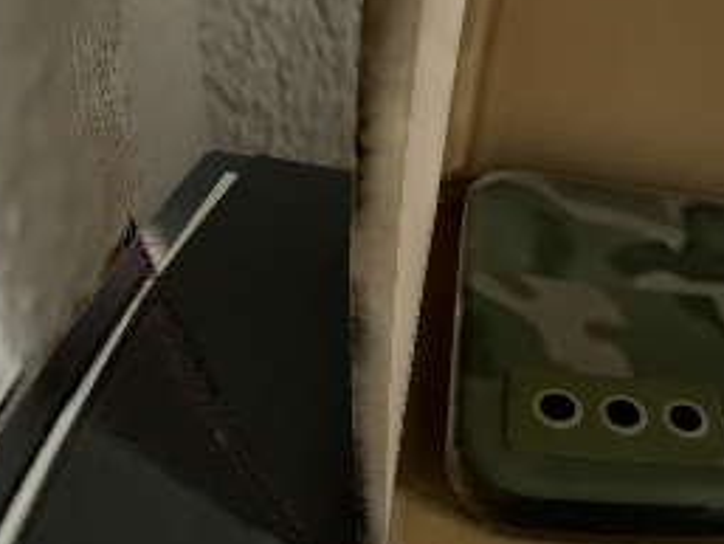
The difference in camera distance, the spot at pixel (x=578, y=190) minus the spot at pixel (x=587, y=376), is 3.8 cm.
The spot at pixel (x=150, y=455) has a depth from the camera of 9.9 cm.
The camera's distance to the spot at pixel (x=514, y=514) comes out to 8.1 cm.
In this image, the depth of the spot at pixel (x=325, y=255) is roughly 13.8 cm.
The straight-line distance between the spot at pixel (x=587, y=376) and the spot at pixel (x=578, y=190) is 5.1 cm.
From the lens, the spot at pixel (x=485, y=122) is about 12.7 cm away.
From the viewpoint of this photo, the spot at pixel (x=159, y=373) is 11.2 cm away.
